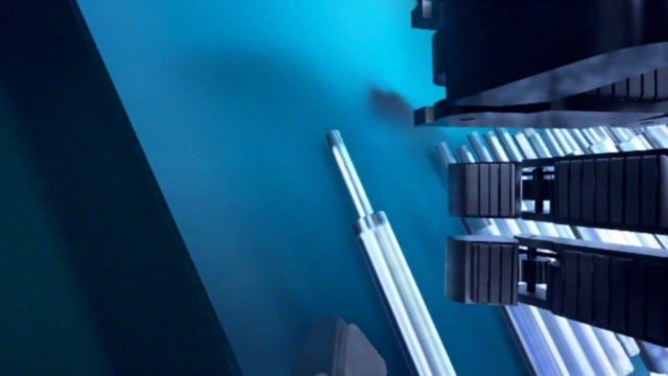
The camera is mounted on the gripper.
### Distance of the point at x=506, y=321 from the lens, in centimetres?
15.3 centimeters

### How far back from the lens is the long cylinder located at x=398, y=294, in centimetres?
12.1 centimeters

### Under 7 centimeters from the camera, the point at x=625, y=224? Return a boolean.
false

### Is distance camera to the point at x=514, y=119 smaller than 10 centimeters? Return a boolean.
true

